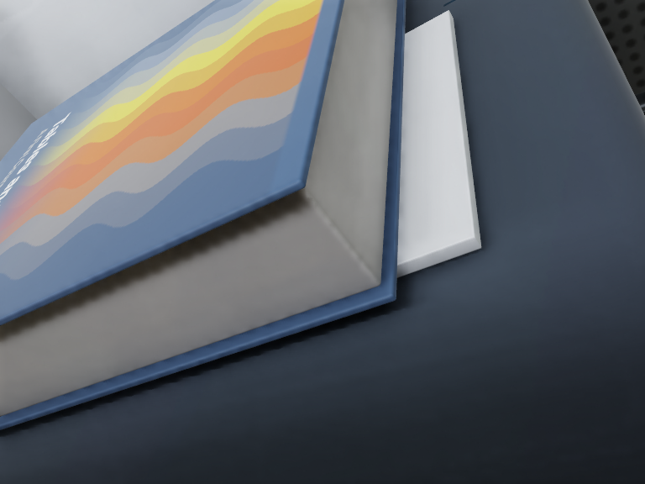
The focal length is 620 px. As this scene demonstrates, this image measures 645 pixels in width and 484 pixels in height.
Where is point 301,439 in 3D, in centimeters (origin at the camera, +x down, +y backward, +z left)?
(4.6, -14.5, 0.5)

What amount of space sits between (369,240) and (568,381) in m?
0.059

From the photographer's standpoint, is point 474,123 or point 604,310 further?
point 474,123

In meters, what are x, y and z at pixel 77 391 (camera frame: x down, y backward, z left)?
(0.050, -0.203, 0.081)

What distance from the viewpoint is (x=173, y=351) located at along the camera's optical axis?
182 millimetres

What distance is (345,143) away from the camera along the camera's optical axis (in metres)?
0.164

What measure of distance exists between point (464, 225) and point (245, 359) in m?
0.073

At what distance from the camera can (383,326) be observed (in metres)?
0.155

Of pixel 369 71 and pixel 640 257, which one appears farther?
pixel 369 71

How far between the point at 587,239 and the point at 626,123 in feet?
0.140

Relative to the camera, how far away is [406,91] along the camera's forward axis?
8.71 inches

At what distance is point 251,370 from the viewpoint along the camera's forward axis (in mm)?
172

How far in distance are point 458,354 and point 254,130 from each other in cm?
7.6

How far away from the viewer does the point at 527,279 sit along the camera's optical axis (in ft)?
0.456

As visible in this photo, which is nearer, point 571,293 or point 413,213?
point 571,293

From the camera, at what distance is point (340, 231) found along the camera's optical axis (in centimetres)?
14.3

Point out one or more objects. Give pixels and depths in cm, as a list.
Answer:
- white flat slab (444, 170): 17.5 cm

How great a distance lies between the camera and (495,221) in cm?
15.7
